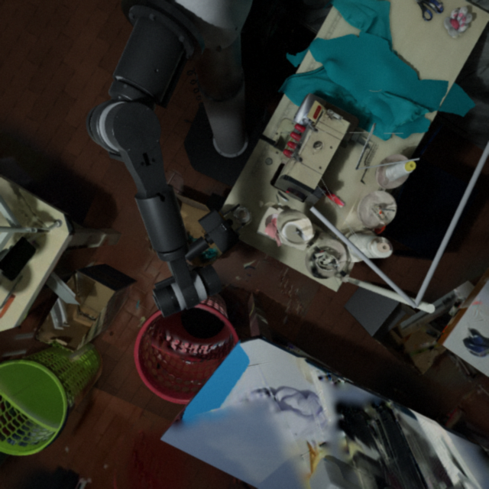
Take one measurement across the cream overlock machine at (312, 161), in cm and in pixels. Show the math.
True size ≈ 26.2 cm
Edges: (299, 190), (333, 116)
Size in pixels = √((333 - 299)² + (190 - 116)²) = 81 px
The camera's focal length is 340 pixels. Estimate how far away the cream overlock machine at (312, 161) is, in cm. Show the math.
Depth = focal length · true size / size in pixels = 340 · 26.2 / 81 = 110.0 cm
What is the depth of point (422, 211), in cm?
163.5
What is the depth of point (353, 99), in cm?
128.5
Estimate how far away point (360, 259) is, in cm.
108.7
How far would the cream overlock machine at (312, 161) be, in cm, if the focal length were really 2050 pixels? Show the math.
Depth = focal length · true size / size in pixels = 2050 · 26.2 / 81 = 663.1 cm
